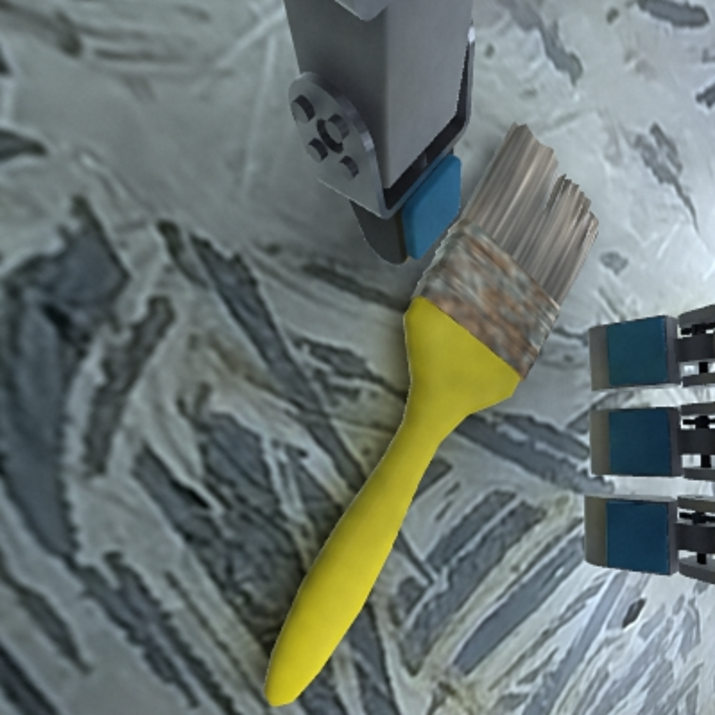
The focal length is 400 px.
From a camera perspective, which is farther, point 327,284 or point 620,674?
point 620,674

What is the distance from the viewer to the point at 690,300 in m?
0.186

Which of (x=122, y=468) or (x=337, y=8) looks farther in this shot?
(x=122, y=468)

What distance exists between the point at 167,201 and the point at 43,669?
0.124 m

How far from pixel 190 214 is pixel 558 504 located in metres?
0.169

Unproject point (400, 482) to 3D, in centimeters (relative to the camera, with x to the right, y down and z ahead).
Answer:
(1.6, 4.2, 12.2)

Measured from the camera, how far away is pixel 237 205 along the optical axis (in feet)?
0.419

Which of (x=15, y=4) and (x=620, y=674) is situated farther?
(x=620, y=674)

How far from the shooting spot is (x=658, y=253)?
179 mm

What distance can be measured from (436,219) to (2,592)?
0.141 metres

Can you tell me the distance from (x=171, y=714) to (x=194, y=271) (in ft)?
0.413

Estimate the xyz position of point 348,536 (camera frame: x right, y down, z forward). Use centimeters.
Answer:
(-0.1, 5.7, 11.7)

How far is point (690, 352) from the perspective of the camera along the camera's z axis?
118 mm

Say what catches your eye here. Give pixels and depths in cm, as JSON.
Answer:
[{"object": "yellow handled paint brush", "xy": [525, 258], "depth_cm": 13.9}]

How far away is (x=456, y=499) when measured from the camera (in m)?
0.139

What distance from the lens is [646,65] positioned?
0.182 meters

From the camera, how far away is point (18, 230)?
0.377ft

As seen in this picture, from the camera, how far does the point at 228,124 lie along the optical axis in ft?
0.423
